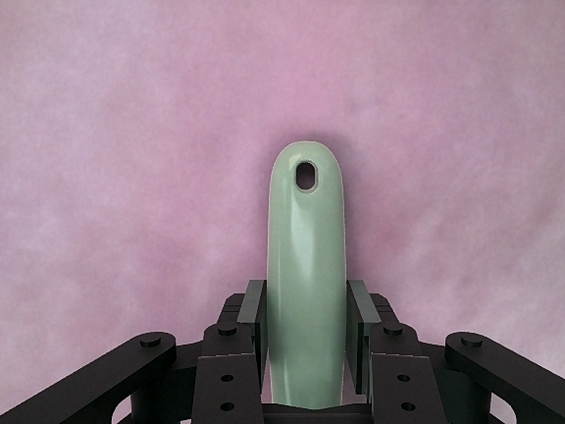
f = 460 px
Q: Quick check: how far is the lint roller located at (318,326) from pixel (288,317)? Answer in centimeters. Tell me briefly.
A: Between the lint roller located at (318,326) and pixel (288,317), the distance is 1.0 cm.
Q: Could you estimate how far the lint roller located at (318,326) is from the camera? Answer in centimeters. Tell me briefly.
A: The camera is separated from the lint roller located at (318,326) by 14.3 cm.
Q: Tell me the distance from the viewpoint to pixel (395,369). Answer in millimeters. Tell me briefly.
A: The distance from the camera to pixel (395,369) is 92 mm.
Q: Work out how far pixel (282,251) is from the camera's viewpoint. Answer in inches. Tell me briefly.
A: Along the camera's viewing axis, pixel (282,251) is 5.8 in out.
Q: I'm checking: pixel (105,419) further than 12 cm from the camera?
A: no
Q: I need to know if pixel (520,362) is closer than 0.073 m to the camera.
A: no
